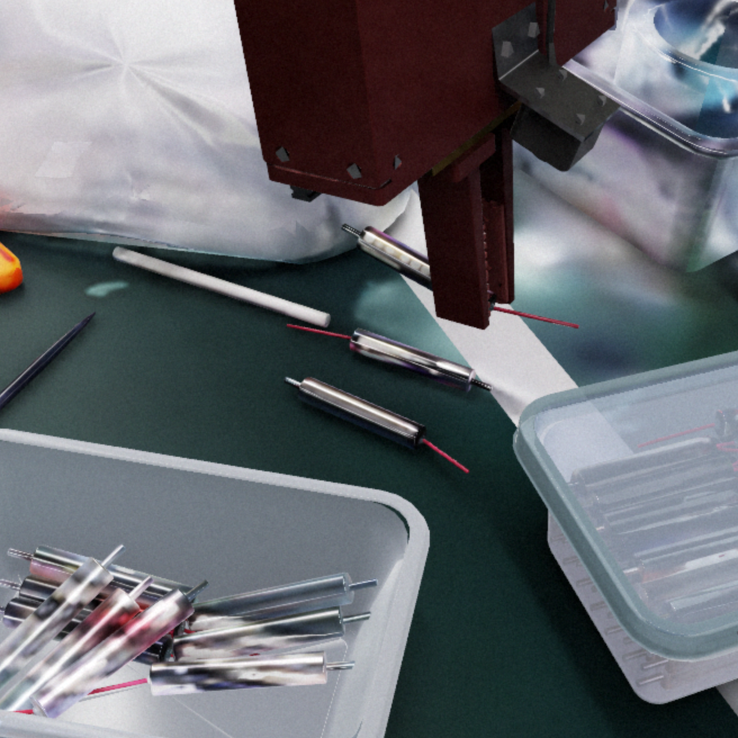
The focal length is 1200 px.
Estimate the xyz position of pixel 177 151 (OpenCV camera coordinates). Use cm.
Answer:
(-9.0, -10.3, 59.3)

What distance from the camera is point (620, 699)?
42.8 cm

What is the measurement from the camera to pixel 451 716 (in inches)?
16.63

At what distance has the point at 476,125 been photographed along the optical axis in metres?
0.394

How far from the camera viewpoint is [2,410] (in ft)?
1.765

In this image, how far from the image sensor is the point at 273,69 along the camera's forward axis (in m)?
0.357

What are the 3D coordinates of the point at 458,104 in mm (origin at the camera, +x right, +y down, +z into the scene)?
(29, -83, 382)

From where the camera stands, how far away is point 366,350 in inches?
22.14

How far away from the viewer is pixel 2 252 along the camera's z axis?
1.967 ft

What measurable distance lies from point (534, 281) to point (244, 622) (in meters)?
0.261

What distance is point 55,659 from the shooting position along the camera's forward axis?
416 mm

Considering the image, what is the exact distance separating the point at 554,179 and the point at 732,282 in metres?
0.119

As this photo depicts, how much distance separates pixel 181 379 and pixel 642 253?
10.00 inches

